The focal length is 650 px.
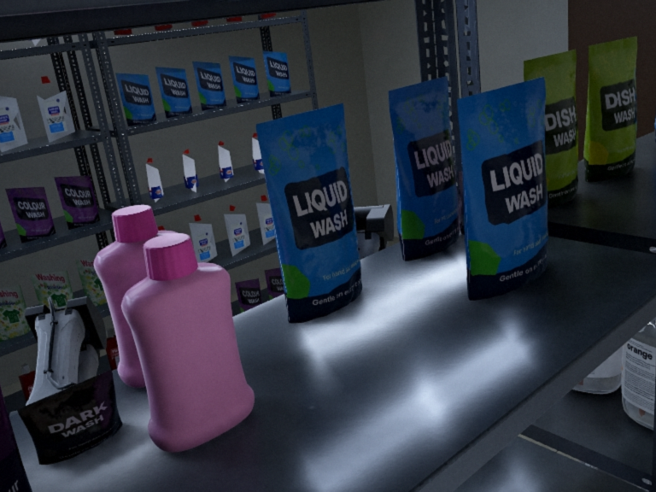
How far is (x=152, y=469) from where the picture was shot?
1.798 feet

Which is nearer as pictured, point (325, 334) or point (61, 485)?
point (61, 485)

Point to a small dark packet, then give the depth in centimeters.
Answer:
(57, 433), 56.4 centimeters

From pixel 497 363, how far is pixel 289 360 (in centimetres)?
21.6

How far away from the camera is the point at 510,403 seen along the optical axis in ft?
1.891

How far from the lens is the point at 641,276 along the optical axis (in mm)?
792

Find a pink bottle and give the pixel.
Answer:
(174, 333)

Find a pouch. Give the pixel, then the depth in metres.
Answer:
(426, 112), 0.906 metres

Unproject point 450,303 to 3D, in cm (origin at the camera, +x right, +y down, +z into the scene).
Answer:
(14.7, 6.9, 78.3)

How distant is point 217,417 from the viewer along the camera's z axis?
571 mm

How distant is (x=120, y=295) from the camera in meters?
0.643

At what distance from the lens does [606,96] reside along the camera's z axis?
3.745 feet

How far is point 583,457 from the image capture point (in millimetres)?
1097

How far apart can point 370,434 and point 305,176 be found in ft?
1.020

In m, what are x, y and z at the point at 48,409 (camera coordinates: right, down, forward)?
(-0.244, 0.143, 0.568)

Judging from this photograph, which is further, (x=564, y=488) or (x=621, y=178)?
(x=621, y=178)

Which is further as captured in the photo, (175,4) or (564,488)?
(564,488)

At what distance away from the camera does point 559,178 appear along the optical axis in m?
1.051

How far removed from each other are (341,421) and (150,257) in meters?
0.220

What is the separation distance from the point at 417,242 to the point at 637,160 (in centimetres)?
64.0
